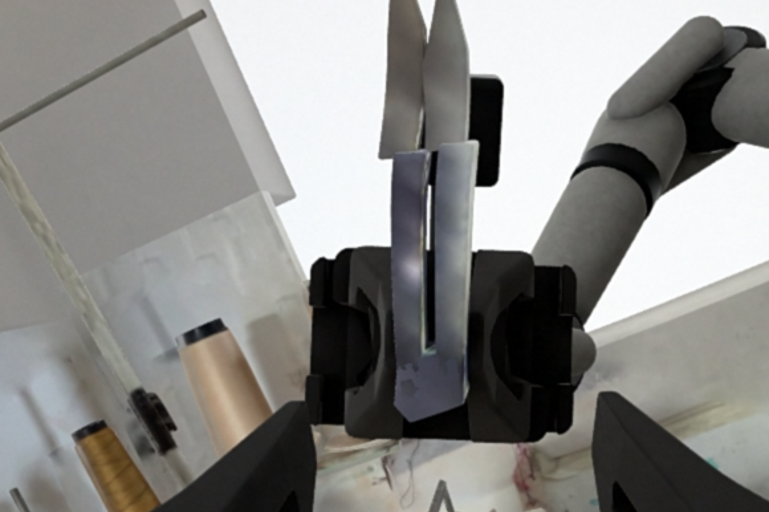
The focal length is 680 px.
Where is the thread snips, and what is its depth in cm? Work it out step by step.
Location: (438, 77)
Edges: (417, 420), (434, 5)
Apparent size = sqrt((434 - 417)**2 + (420 - 5)**2) = 415 px
True size ~ 9.6 cm
Distance from the camera = focal length * true size / apparent size = 680 * 9.6 / 415 = 15.7 cm
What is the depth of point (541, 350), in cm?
26.7
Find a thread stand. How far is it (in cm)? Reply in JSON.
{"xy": [155, 426], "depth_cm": 74.2}
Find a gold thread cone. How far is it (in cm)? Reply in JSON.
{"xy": [97, 456], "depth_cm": 64.5}
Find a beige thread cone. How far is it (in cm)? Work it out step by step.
Location: (207, 356)
Edges: (195, 399), (251, 370)
Apparent size = sqrt((251 - 195)**2 + (399 - 370)**2) = 63 px
True size ~ 6.4 cm
Distance from the camera = focal length * true size / apparent size = 680 * 6.4 / 63 = 69.1 cm
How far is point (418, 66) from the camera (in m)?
0.15
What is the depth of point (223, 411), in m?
0.70
